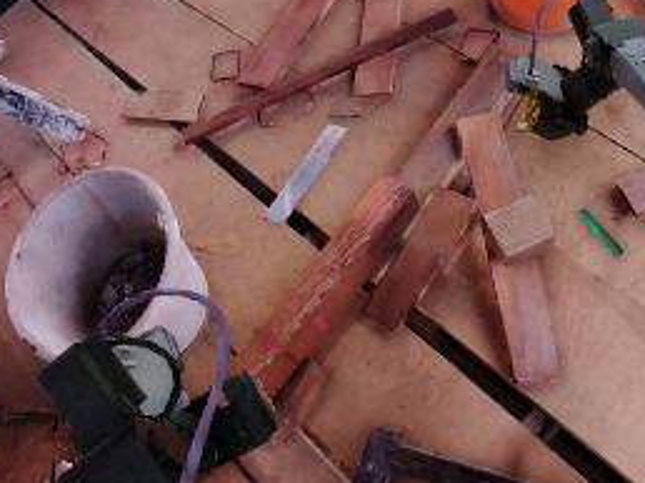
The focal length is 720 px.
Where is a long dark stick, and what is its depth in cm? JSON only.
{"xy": [381, 43], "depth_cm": 121.8}
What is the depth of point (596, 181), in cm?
99.0
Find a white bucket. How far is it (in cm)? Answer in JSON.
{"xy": [131, 216], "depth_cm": 108.3}
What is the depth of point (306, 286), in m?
0.928
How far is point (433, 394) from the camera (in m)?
0.917
